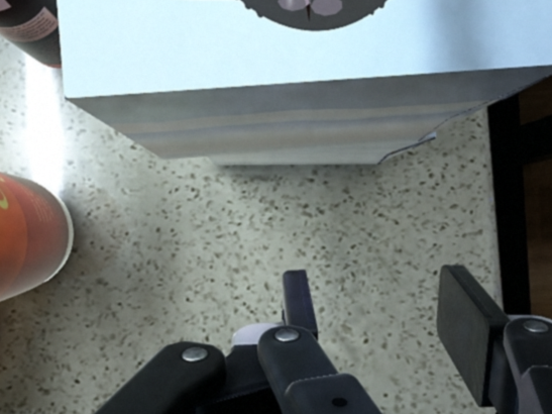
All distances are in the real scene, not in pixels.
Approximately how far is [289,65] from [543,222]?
4.159 ft

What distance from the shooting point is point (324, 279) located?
385 mm

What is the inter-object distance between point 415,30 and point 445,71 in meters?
0.011

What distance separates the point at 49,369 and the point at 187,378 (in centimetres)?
30.9

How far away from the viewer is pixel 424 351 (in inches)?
15.21

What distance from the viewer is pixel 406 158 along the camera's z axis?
0.388 meters

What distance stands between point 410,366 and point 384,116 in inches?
9.79

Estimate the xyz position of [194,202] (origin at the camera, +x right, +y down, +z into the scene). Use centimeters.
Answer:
(-5.2, -0.3, 38.4)

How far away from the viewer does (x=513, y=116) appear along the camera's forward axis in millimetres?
1164

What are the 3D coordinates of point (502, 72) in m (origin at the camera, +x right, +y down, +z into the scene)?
(0.050, -0.030, 0.133)

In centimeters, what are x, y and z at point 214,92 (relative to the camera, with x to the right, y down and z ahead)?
(-1.3, -2.5, 13.1)

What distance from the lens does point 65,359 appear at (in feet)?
1.247

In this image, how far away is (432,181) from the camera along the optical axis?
389 millimetres

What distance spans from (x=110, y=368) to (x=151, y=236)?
0.285 ft

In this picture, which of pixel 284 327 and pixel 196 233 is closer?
pixel 284 327

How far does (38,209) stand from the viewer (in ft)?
1.051

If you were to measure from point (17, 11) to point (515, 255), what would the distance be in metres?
1.067

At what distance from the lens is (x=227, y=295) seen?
38.4 cm

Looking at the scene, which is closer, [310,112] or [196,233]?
[310,112]

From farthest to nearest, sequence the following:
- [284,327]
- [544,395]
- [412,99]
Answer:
[412,99]
[284,327]
[544,395]

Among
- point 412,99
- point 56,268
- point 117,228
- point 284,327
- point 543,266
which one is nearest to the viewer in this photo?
point 284,327

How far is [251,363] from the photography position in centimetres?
12.2

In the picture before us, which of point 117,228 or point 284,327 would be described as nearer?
point 284,327
